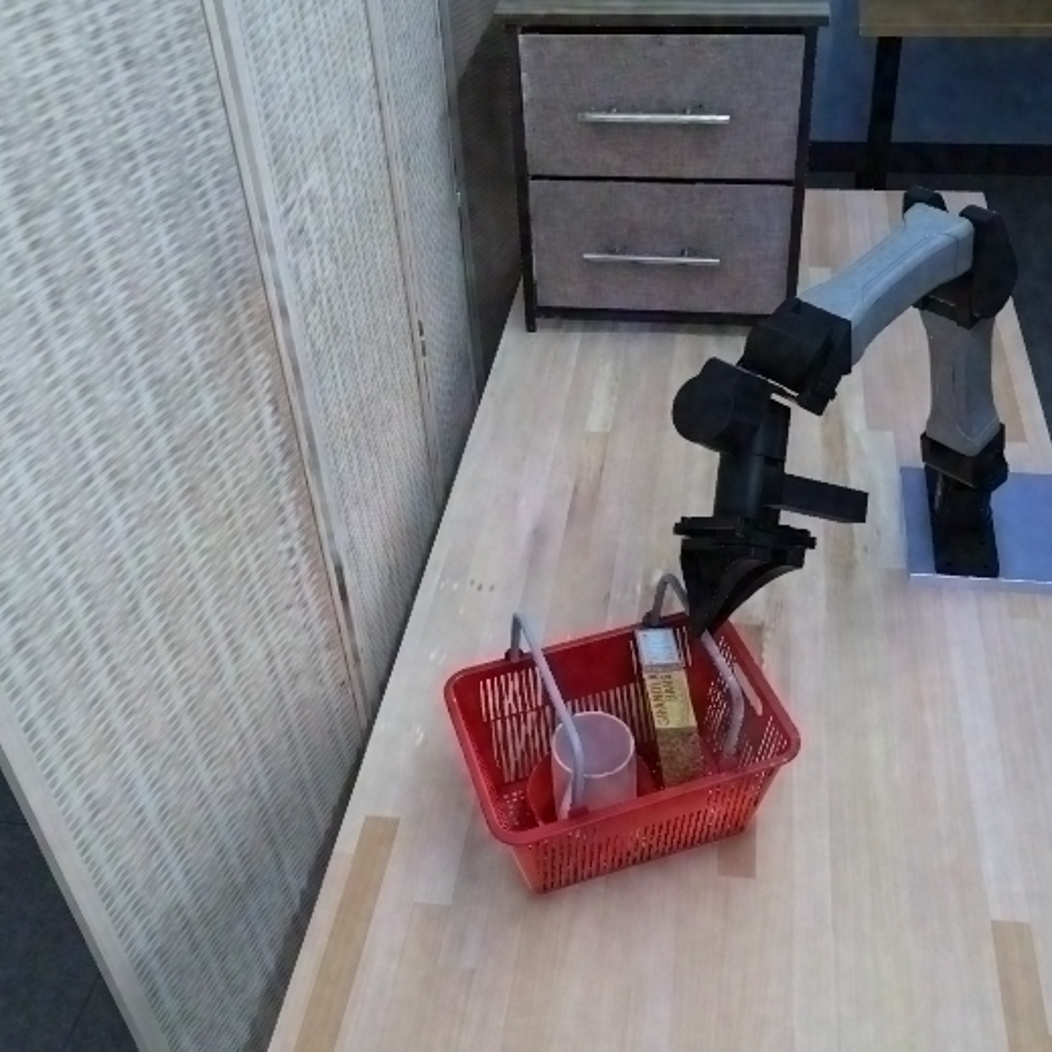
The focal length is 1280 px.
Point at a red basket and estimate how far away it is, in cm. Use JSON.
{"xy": [596, 669], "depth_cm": 122.8}
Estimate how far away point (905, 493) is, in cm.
155.2
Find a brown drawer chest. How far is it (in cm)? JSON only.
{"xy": [710, 65], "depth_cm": 163.2}
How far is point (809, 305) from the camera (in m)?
1.098
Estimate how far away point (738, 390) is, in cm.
102.4
